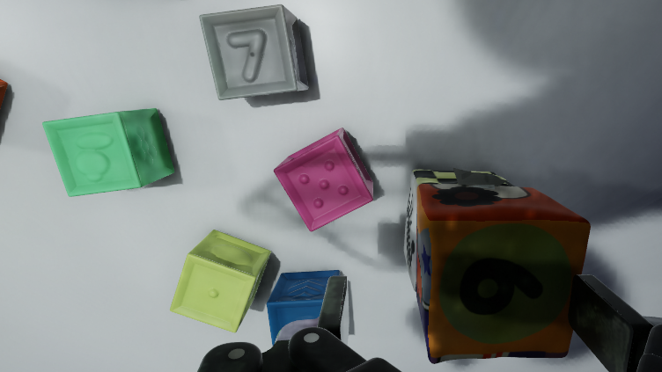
Depth reading at the orange purple patterned cube at <471, 266>? Use cm. Number only. Answer: 19.0
Report the depth value at the grey cube at <264, 61>. Use cm. Number only. Answer: 28.2
Depth of the pink cube at <320, 197> from the viewer? Use cm. Number only. Answer: 30.0
